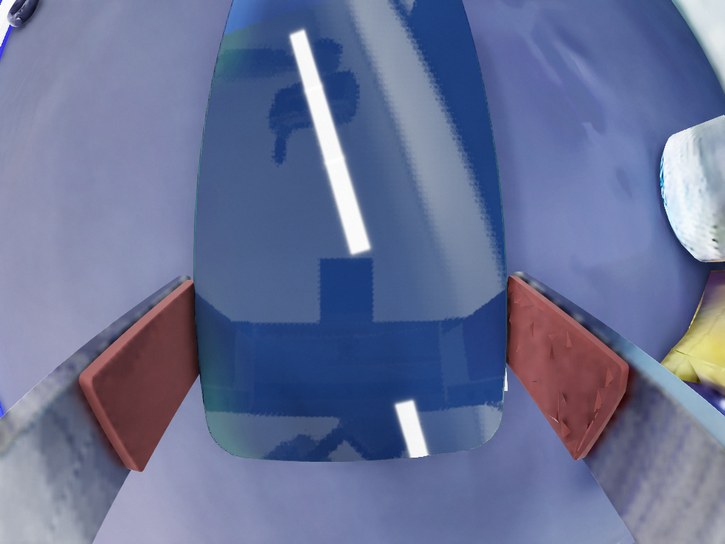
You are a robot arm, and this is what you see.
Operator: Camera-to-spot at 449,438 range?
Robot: I'd say 2.7 inches.
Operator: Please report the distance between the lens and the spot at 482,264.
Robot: About 2.8 inches from the camera.
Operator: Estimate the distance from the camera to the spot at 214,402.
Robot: 2.6 inches from the camera.
